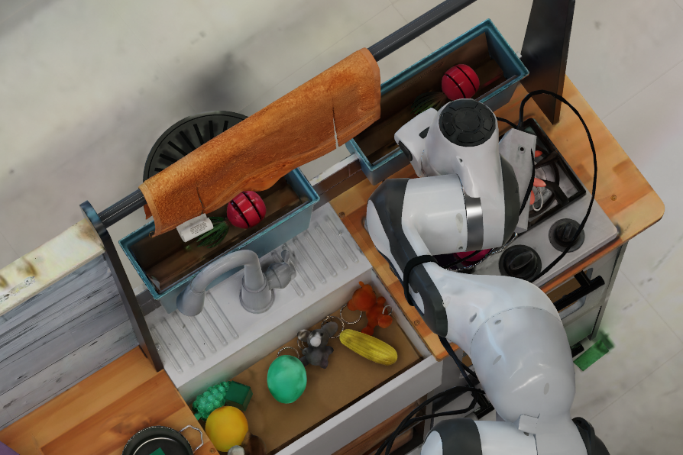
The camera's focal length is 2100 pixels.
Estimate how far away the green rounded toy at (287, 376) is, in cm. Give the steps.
True size ~ 6.7 cm
Edges: (287, 355), (287, 402)
Size in pixels = 402 - 355 = 47 px
Distance = focal length * true size / size in pixels = 2100 * 6.7 / 47 = 299.4 cm
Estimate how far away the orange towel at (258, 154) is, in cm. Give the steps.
True size ~ 32.5 cm
Edges: (154, 220), (380, 78)
Size in pixels = sqrt((380 - 154)**2 + (220 - 78)**2) = 267 px
Distance = focal length * true size / size in pixels = 2100 * 32.5 / 267 = 255.6 cm
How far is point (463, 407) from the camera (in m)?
3.37
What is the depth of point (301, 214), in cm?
286.1
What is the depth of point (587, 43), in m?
3.71
